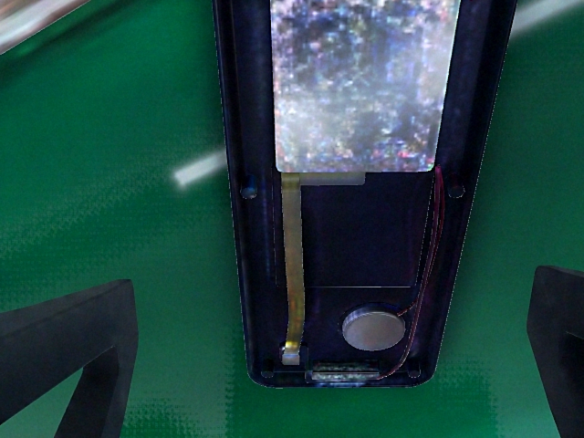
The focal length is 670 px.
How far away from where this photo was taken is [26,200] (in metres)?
0.17

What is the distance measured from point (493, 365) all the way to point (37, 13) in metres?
0.16

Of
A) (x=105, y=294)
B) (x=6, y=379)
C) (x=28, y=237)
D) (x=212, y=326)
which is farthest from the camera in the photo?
(x=212, y=326)

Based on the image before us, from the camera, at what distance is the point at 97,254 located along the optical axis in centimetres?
17.8

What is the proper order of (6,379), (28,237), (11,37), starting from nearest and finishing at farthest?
(6,379), (11,37), (28,237)

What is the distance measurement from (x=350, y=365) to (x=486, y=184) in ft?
0.23

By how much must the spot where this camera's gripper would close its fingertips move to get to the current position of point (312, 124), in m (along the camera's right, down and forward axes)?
(-0.003, -0.036, 0.011)

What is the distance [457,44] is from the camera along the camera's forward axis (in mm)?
131

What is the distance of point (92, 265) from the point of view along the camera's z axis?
181mm

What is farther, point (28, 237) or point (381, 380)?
point (381, 380)

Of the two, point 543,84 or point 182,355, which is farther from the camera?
point 182,355

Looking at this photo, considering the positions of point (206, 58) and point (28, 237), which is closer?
point (206, 58)

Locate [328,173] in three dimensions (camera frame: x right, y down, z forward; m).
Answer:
(0.008, -0.010, 0.148)

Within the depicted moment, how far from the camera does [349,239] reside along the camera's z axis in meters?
0.16

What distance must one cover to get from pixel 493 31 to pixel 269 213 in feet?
0.21

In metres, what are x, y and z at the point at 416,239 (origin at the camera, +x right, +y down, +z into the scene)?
(0.031, 0.005, 0.164)

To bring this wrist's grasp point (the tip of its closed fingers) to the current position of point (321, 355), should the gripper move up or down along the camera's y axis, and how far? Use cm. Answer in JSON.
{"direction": "down", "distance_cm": 2.4}

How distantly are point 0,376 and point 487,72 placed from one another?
10.5cm

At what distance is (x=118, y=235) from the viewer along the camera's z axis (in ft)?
0.57

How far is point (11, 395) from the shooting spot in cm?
7.6

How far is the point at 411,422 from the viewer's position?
0.763 ft

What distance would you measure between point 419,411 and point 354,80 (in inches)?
5.39

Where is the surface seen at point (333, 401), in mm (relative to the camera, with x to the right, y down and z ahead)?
(14, 61, 224)

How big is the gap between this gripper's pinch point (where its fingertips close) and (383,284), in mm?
50

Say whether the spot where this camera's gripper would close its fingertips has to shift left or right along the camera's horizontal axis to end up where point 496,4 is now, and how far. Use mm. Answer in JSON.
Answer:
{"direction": "right", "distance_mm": 31}

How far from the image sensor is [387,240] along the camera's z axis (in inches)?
6.47

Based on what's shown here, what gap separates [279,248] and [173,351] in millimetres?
62
